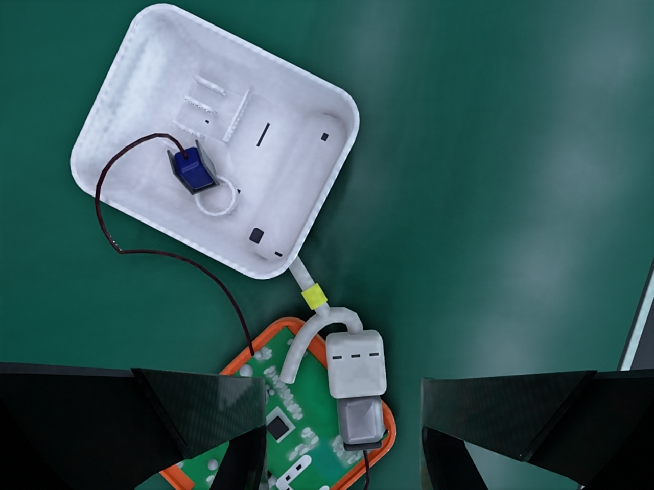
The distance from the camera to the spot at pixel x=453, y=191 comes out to 14.9 centimetres.
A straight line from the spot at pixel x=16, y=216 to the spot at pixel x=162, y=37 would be 9.1 centimetres long.
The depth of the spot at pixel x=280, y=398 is 14.6 centimetres.
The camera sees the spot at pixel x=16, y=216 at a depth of 15.7 centimetres.
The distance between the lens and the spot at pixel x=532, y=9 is 14.6 centimetres.
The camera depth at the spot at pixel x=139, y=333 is 15.7 centimetres.
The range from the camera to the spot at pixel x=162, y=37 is 13.8 centimetres.
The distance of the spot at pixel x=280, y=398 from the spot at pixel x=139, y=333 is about 6.1 centimetres.
